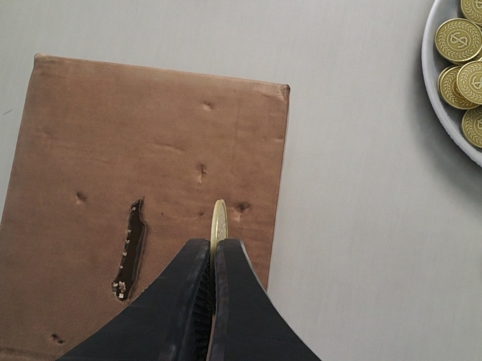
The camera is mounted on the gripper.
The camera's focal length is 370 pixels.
- Should the end effector go left or right so it's aligned with the gold coin at pixel [465, 36]? Answer in JSON.
- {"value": "right"}
- How far forward is the gold coin at pixel [465, 36], measured from the fingertips along where the gripper points in cm? Answer in JSON.
- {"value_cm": 21.4}
- wrist cam: the gold coin at pixel [465, 36] above or below the jaws' center line, how far
Answer in cm. Answer in JSON. Positive means down.
- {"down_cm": -5.6}
